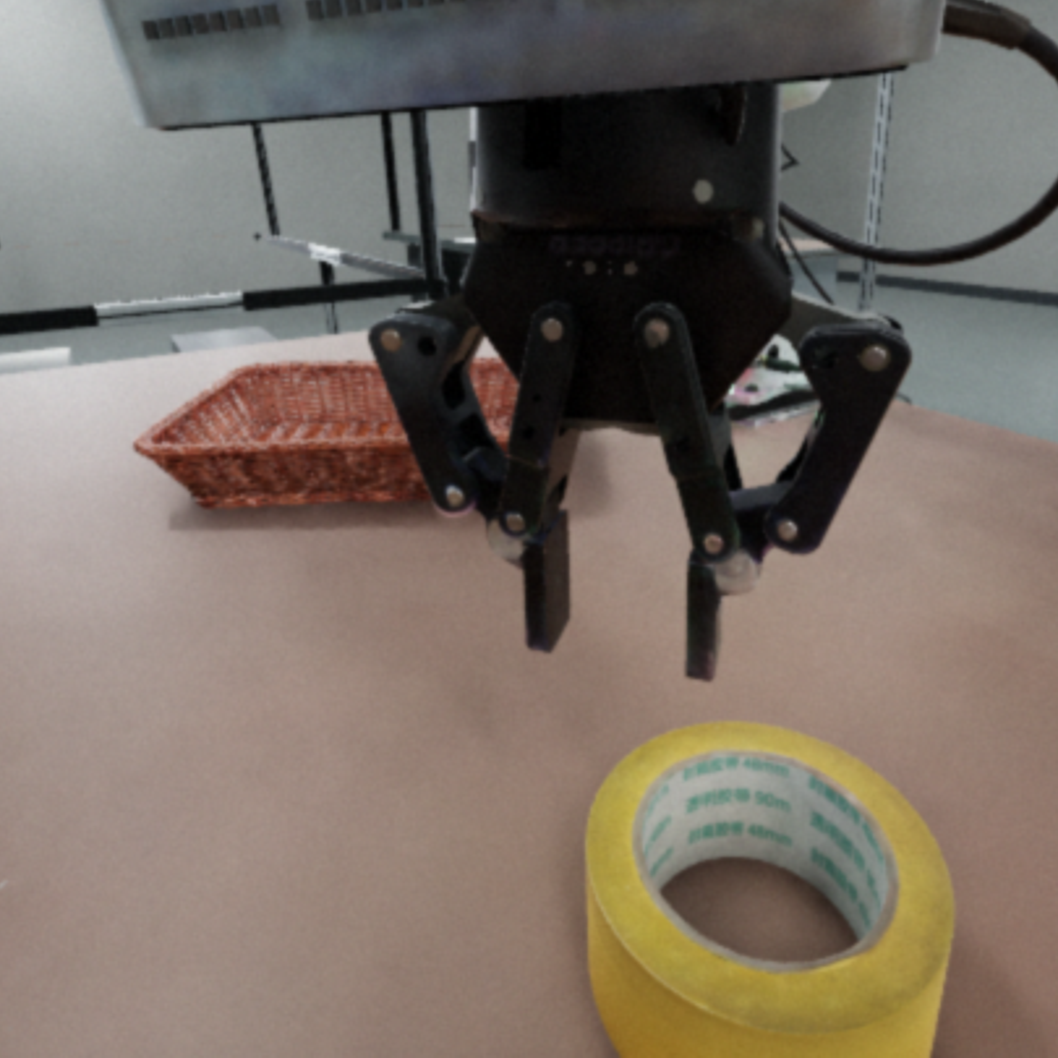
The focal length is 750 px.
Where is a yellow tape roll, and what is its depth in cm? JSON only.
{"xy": [701, 769], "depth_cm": 26.9}
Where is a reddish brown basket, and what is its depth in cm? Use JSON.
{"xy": [270, 458], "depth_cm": 57.6}
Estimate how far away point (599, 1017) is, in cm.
23.2
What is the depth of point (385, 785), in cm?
32.4
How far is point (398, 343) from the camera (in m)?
0.20
